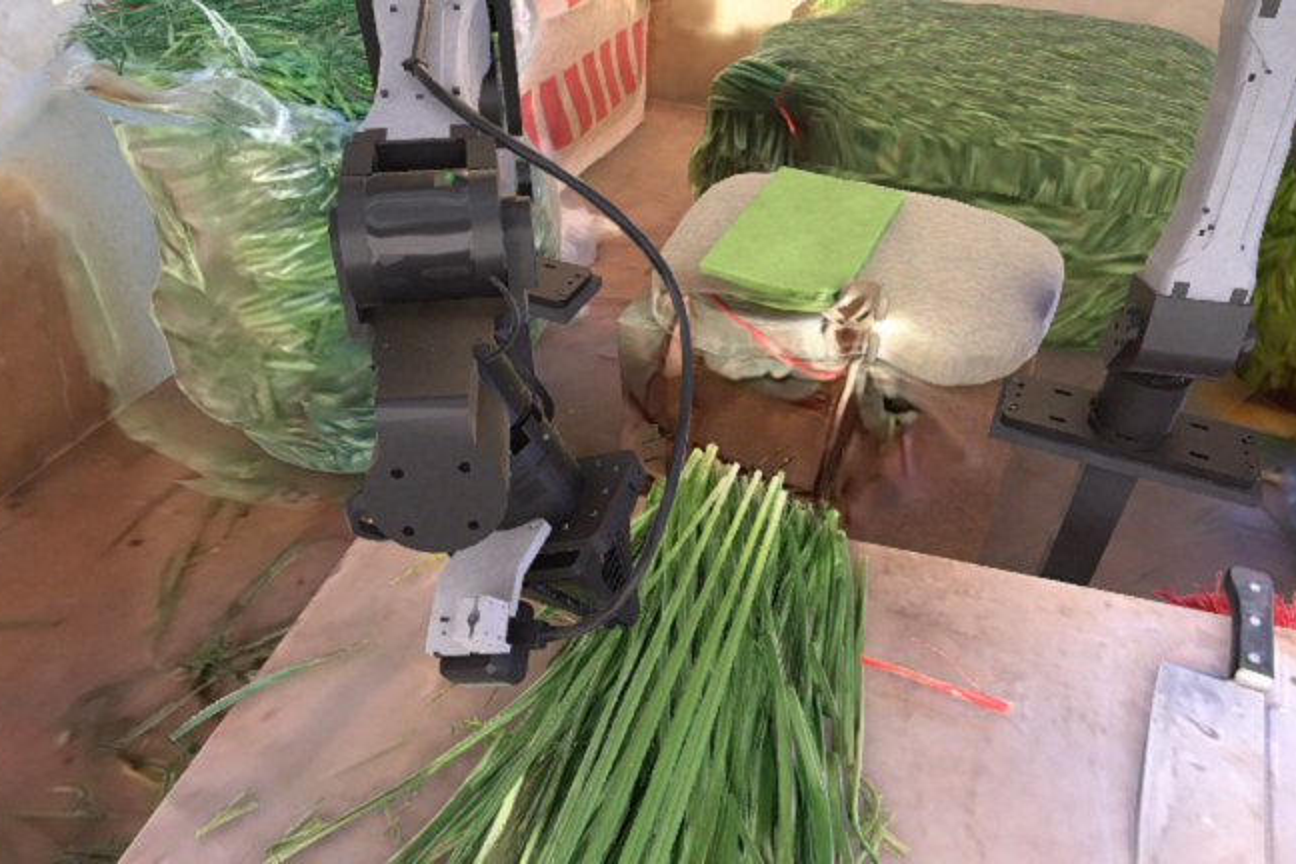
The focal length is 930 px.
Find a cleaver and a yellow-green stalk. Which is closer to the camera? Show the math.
Cleaver: at (1175, 793), depth ≈ 54.0 cm
Yellow-green stalk: at (499, 797), depth ≈ 44.1 cm
Depths: 44.1 < 54.0
Closer: yellow-green stalk
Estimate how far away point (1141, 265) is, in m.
1.319
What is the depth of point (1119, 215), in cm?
128.5
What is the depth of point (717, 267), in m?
1.000
